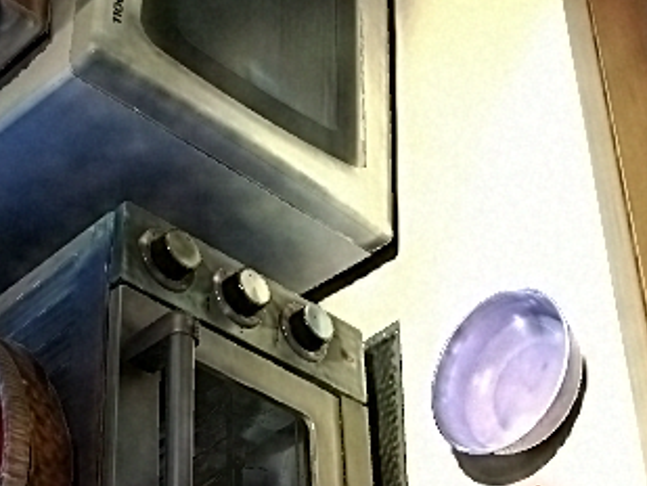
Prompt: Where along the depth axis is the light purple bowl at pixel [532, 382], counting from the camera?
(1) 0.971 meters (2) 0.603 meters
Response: (1) 0.971 meters

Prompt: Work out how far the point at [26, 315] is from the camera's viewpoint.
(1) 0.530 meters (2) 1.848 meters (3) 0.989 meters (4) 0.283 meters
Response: (3) 0.989 meters

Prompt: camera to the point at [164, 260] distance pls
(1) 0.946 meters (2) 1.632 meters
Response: (1) 0.946 meters

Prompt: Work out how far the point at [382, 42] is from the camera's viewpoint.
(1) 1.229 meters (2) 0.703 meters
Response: (1) 1.229 meters

